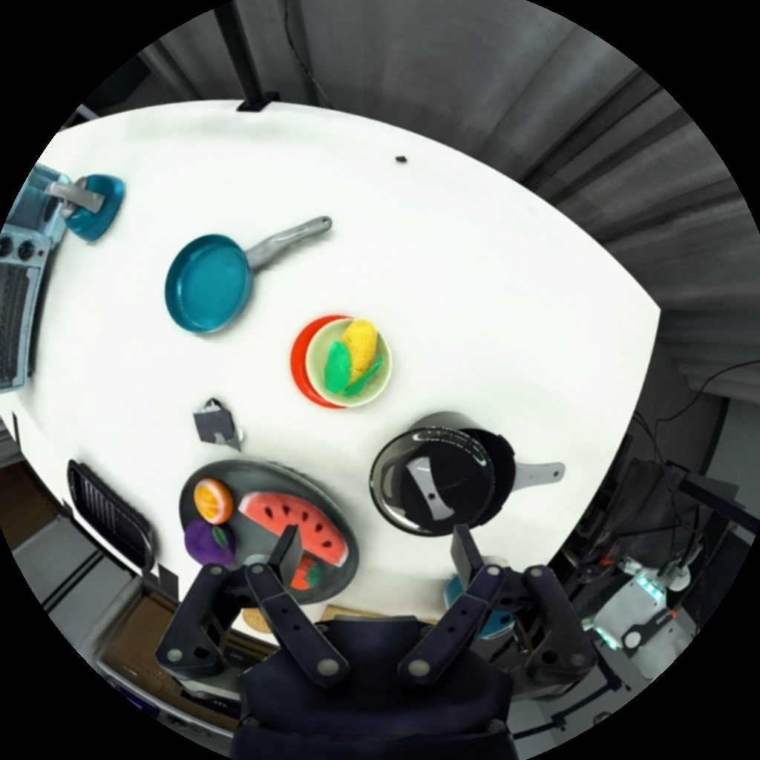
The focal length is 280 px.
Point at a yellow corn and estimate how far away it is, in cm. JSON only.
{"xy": [351, 348], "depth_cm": 23.9}
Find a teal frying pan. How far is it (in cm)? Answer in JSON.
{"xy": [194, 293], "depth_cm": 27.5}
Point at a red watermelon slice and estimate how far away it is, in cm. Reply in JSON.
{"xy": [318, 526], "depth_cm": 27.9}
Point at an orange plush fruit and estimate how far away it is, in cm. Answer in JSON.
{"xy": [218, 506], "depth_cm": 26.9}
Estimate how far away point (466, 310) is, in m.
0.295
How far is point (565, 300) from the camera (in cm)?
29.7
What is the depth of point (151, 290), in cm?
27.3
